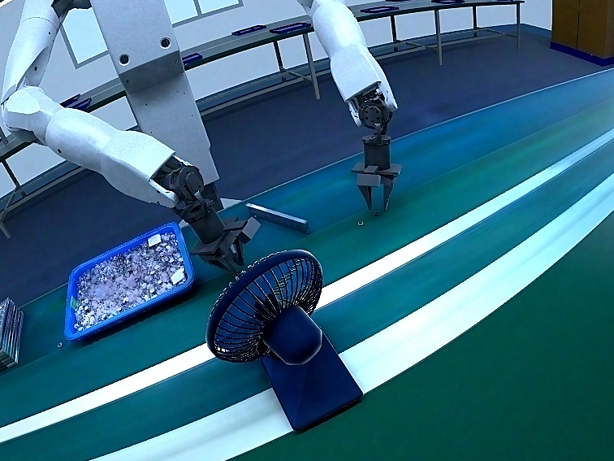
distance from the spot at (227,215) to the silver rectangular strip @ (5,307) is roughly 26.5 inches
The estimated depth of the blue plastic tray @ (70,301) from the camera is 29.7 inches.
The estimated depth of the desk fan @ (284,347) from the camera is 18.0 inches.
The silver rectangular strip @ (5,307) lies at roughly 28.3 inches from the camera.
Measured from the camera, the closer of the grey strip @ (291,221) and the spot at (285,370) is the spot at (285,370).
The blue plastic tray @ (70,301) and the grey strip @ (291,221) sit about 22.8 inches from each other.
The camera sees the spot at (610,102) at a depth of 46.1 inches.
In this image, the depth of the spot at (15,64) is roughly 23.7 inches.
